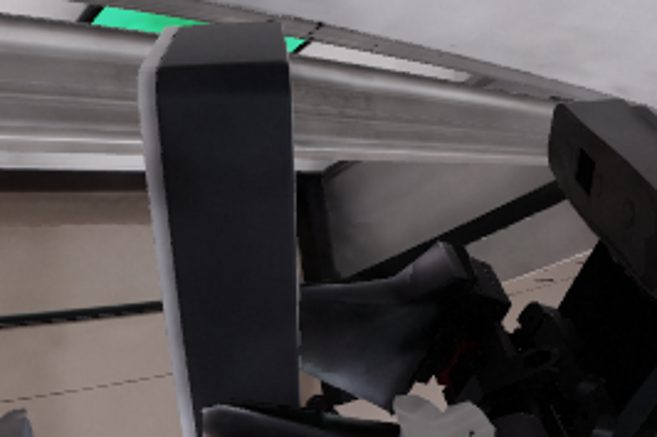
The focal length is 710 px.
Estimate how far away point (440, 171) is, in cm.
156.7
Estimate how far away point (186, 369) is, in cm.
15.3
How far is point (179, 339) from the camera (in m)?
0.150
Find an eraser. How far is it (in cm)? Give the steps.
Location: (243, 253)
Edge pixels: (158, 274), (296, 267)
Size in pixels = √((296 - 158)² + (274 - 267)²) = 138 px
True size ≈ 2.8 cm
Distance = focal length × true size / size in pixels = 710 × 2.8 / 138 = 14.4 cm
